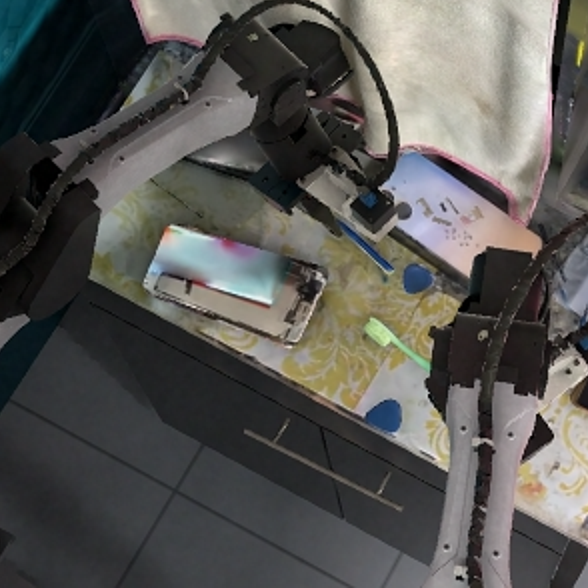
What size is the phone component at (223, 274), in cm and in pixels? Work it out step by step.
Real size ≈ 16.0 cm
Edges: (156, 251), (313, 306)
Size in the image = √((313 − 156)² + (306 − 251)²) = 166 px
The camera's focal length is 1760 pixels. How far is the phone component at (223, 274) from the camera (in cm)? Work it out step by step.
Distance from the camera = focal length × real size / size in the image = 1760 × 16.0 / 166 = 169.6 cm
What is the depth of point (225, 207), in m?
1.705
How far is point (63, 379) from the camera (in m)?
2.373
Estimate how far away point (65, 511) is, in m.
2.312
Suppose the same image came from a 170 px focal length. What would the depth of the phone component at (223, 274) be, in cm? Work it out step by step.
Distance from the camera = focal length × real size / size in the image = 170 × 16.0 / 166 = 16.4 cm
